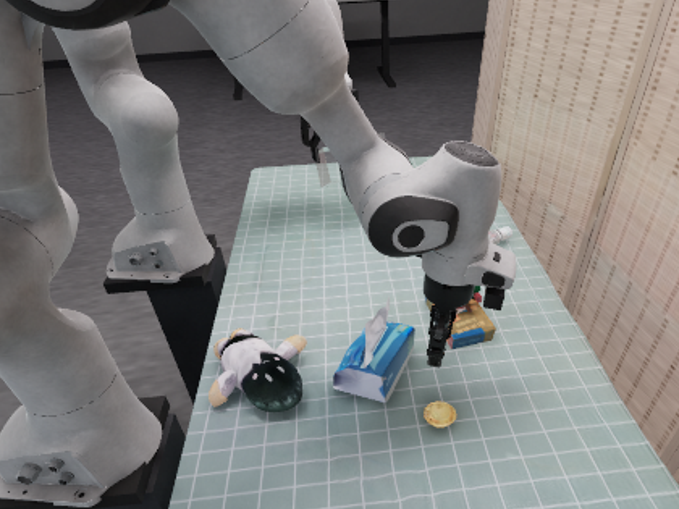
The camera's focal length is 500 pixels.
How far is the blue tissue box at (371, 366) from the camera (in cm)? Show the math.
Actual size ~ 14.1 cm
Opposite edges: (357, 395), (394, 321)
Size in pixels = sqrt((394 - 357)**2 + (395 - 321)**2) = 83 px
Distance from the camera = focal length * actual size / size in pixels = 500 * 14.1 / 83 = 84.9 cm
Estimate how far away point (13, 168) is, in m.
0.436
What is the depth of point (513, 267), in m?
0.683
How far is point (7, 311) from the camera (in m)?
0.462
